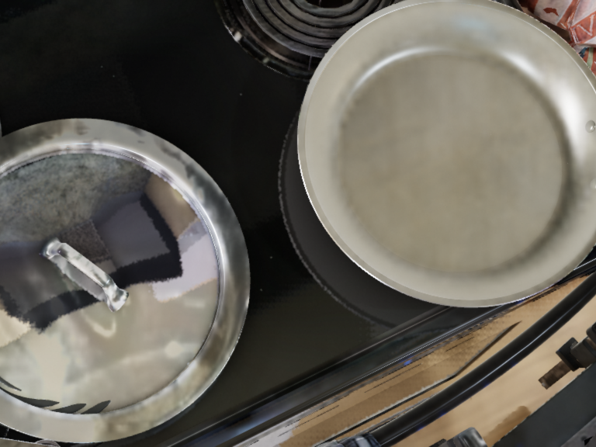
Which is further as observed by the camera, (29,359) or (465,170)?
(465,170)

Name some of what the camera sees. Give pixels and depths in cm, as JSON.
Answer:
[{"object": "silver pan lid", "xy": [129, 290], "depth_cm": 155.1}, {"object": "silver frying pan", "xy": [443, 126], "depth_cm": 164.9}]

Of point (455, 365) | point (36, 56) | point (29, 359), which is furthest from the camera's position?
point (455, 365)

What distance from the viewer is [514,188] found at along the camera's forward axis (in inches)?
64.60

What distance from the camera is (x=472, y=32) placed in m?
1.668

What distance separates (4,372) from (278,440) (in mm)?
325

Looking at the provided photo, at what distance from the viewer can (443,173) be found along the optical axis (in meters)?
1.635

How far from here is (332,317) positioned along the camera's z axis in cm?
160.1

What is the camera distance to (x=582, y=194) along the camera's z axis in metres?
1.637

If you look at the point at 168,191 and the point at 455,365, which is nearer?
the point at 168,191

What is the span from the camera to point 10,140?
1.582 metres

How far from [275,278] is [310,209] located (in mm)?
79

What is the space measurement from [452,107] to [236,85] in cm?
21.5

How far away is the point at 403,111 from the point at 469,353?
40.3 cm

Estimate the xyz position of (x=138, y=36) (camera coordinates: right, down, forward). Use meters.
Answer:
(-0.158, -0.186, 1.656)

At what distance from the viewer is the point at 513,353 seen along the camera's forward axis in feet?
5.508

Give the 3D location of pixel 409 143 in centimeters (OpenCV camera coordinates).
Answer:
(10.9, -7.8, 163.9)

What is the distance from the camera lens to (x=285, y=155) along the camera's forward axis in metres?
1.642
